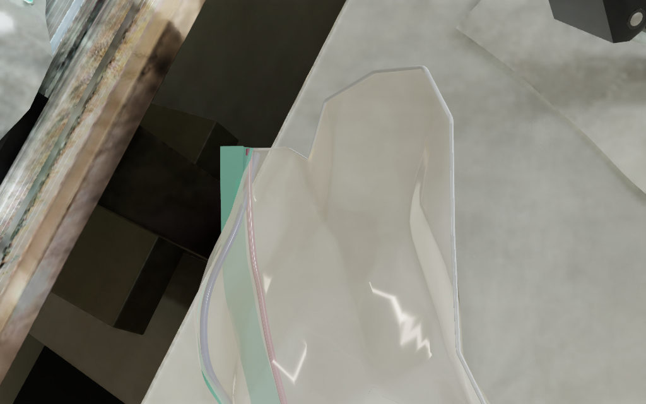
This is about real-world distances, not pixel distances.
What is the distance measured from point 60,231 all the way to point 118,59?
0.505 feet

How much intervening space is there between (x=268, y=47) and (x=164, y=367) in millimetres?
1366

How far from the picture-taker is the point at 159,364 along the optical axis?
1.33 metres

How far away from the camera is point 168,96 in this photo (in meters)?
1.63

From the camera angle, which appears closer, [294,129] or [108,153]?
[294,129]

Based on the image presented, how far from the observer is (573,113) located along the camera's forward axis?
22.4cm

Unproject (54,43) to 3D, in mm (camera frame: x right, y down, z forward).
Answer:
(-248, -146, 563)

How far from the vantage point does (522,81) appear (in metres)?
0.24

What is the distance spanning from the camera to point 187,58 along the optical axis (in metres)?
1.66

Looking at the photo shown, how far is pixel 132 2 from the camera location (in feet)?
1.70

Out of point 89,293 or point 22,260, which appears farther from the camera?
point 89,293

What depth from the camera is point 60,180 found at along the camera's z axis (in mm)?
507

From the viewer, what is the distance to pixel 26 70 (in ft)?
1.57

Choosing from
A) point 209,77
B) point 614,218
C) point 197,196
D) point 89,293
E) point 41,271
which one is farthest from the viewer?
point 209,77

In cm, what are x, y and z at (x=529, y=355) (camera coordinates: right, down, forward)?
(6.8, 5.1, 20.1)

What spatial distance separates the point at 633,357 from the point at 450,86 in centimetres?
12.3

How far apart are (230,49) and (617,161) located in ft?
4.86

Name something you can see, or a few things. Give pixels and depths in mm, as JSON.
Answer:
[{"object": "clear zip bag", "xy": [311, 245], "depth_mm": 170}]
